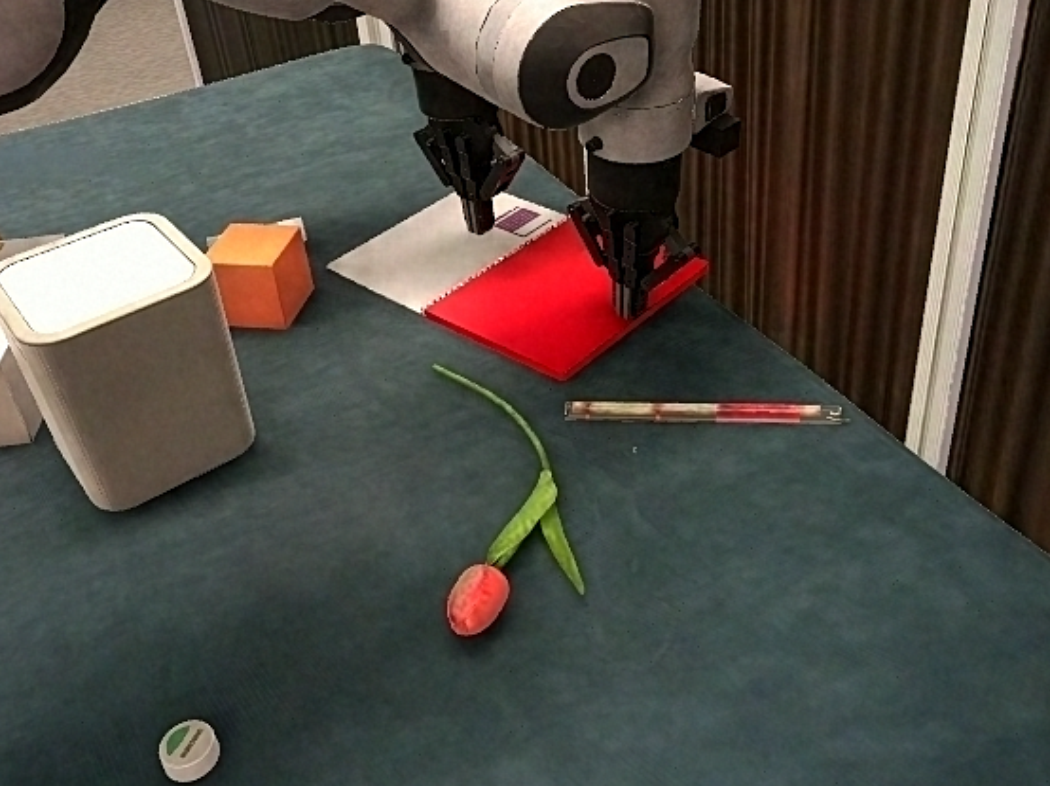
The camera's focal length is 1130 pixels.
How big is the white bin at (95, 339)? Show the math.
True size ≈ 20.4 cm
Edge pixels: (76, 233), (193, 476)
Apparent size = √((193 − 76)² + (476 − 233)²) = 270 px
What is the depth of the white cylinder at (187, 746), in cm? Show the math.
True size ≈ 3.4 cm
Edge pixels: (178, 723), (200, 778)
Apparent size = √((200 − 178)² + (778 − 723)²) = 59 px
Distance = focal length × true size ÷ apparent size = 1130 × 3.4 ÷ 59 = 65.1 cm
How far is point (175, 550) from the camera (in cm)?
79.6
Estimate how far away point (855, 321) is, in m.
1.068
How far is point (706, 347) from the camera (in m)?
0.952
